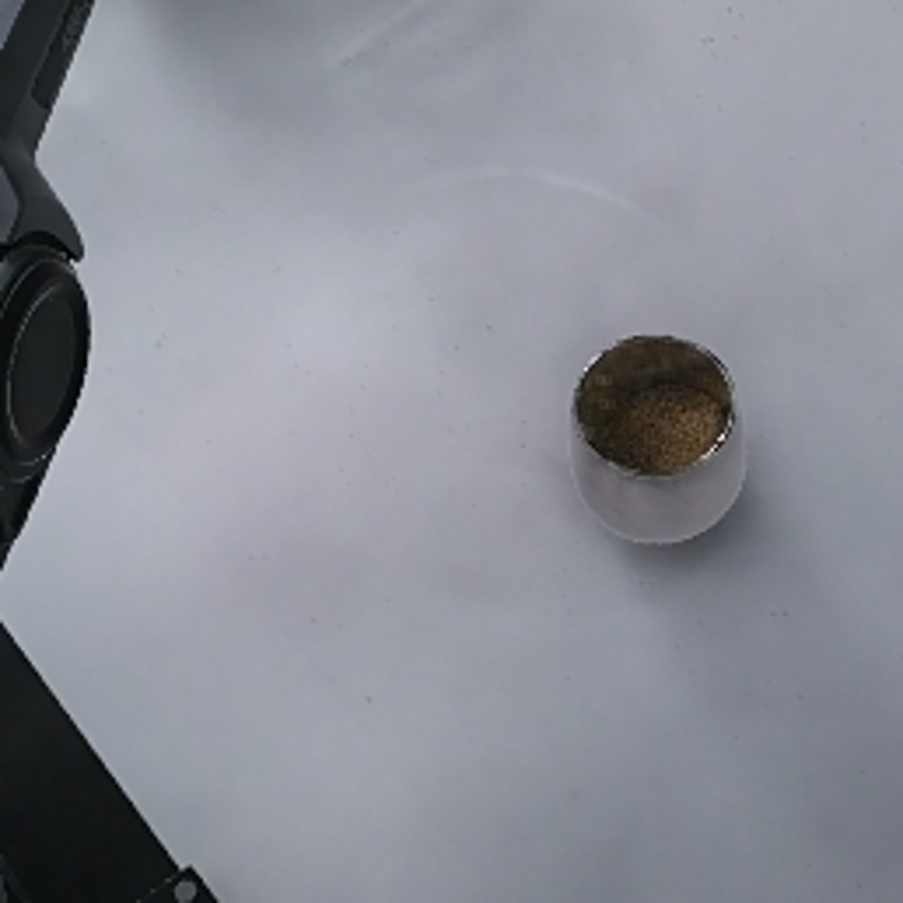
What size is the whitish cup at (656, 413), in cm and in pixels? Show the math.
Actual size ≈ 8.8 cm
Opposite edges: (656, 332), (656, 541)
Apparent size = 541 - 332 = 209 px
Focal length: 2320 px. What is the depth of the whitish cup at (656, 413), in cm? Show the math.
Depth = focal length * actual size / apparent size = 2320 * 8.8 / 209 = 97.7 cm
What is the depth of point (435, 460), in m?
1.032
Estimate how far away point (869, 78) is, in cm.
112.1
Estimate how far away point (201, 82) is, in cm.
114.2
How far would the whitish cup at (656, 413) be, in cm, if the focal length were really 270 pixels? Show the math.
Depth = focal length * actual size / apparent size = 270 * 8.8 / 209 = 11.4 cm
